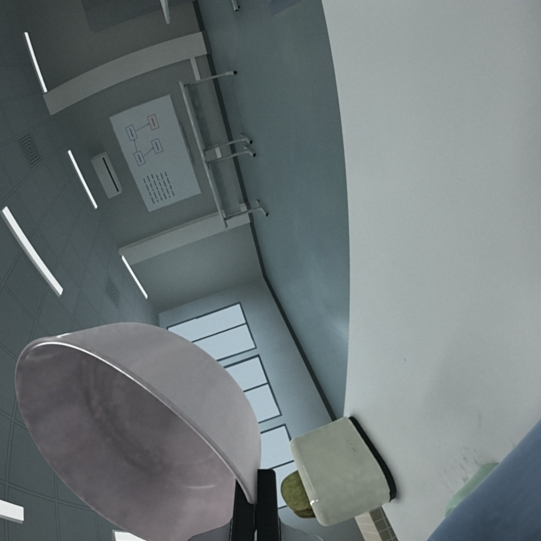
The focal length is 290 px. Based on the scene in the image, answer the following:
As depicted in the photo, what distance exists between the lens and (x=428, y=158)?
0.174 metres

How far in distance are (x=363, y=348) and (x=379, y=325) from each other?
0.313ft

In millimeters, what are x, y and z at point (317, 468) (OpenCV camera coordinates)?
(98, 393, 489)

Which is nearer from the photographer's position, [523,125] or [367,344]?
[523,125]

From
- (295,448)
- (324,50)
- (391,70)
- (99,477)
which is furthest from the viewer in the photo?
(324,50)

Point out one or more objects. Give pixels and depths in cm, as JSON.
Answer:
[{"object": "white toaster", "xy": [330, 474], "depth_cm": 46.6}, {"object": "blue cup", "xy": [470, 532], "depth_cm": 6.6}, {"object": "pink bowl", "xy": [97, 404], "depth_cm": 12.8}]

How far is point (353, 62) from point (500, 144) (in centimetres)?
14.7

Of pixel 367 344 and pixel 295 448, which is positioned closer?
pixel 367 344

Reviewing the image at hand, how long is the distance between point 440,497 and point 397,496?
226mm

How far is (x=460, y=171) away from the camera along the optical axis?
0.491 feet

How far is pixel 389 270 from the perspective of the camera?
0.283m

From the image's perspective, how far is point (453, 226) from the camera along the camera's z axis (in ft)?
0.570

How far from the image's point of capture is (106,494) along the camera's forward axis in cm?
10.6

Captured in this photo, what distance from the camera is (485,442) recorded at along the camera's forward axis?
17.5 centimetres

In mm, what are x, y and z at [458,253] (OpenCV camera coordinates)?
(132, -13, 178)

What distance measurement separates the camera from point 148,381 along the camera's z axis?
68 mm

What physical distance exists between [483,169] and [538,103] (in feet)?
0.182

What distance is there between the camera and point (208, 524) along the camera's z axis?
98 millimetres
